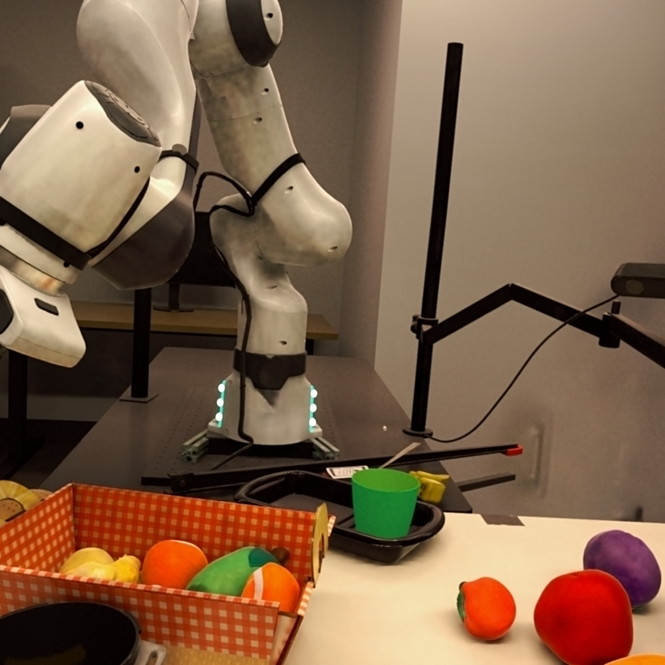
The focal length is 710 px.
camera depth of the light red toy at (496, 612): 0.629 m
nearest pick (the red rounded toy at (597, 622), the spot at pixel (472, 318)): the red rounded toy at (597, 622)
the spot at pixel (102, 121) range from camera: 0.489 m
